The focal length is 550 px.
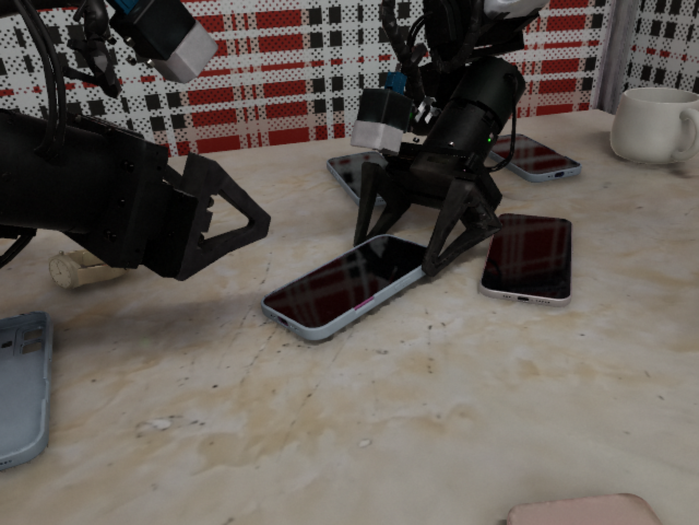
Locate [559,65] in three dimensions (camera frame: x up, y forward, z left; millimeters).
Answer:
(342, 945, -365)

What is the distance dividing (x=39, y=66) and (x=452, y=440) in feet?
2.481

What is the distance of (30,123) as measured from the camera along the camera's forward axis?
26.5cm

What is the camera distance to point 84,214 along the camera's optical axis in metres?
0.286

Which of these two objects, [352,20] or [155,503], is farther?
[352,20]

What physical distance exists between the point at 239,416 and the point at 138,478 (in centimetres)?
6.6

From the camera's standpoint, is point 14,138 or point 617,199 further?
point 617,199

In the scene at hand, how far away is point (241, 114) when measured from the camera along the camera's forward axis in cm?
86.8

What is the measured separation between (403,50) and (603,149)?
45.5 centimetres

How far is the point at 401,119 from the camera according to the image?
42.1cm

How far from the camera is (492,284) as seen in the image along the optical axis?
1.454 feet

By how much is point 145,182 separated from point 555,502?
253mm

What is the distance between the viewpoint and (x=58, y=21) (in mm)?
735

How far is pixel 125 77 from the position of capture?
2.602 ft

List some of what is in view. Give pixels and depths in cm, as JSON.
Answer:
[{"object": "white cup", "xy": [654, 126], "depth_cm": 65.5}, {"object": "black phone", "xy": [528, 249], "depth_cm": 48.9}, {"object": "beige wristwatch", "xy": [64, 267], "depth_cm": 46.2}, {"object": "blue phone case", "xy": [540, 176], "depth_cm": 64.4}]

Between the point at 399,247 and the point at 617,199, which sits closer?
the point at 399,247

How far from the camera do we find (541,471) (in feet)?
0.965

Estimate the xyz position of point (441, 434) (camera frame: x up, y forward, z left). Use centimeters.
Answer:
(-10.1, 31.9, -5.4)
